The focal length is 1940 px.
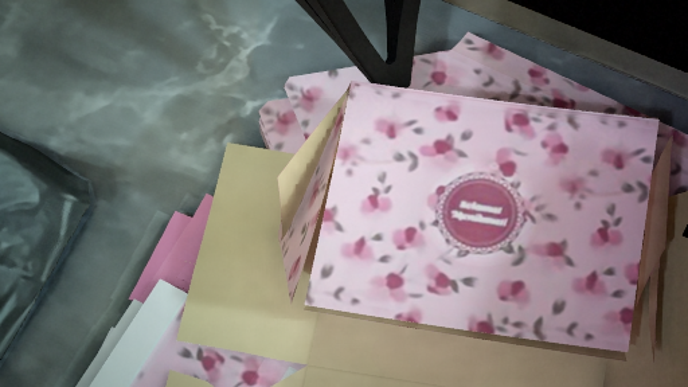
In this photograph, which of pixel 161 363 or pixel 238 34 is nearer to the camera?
pixel 161 363

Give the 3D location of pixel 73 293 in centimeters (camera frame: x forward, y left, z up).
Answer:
(95.2, 13.3, -4.9)

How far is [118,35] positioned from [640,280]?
0.305m

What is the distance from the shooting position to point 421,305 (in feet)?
2.839

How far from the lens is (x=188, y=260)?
94.8 centimetres

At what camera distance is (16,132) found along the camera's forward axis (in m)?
0.993

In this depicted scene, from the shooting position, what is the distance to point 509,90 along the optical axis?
3.252ft

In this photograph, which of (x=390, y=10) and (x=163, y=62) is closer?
(x=390, y=10)

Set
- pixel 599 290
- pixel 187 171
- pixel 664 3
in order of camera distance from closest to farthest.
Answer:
pixel 599 290, pixel 187 171, pixel 664 3

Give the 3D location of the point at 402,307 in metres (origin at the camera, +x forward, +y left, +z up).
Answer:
(0.865, -0.026, -0.051)

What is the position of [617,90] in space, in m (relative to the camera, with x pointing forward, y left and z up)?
(1.007, -0.142, 0.053)

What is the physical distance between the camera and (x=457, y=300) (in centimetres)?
86.6

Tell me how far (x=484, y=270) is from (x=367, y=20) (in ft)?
0.672

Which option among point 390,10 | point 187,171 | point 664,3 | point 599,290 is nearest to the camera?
point 599,290

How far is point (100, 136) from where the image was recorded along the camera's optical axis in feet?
3.256

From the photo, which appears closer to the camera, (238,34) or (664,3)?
(238,34)

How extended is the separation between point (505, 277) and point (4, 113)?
0.289 m

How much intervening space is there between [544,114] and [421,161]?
0.062 meters

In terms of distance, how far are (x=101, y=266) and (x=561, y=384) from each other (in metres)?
0.233

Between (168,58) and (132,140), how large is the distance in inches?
2.03

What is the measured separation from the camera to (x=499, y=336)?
0.861 metres

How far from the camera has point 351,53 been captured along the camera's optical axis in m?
0.906

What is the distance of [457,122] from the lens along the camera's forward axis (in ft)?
2.964
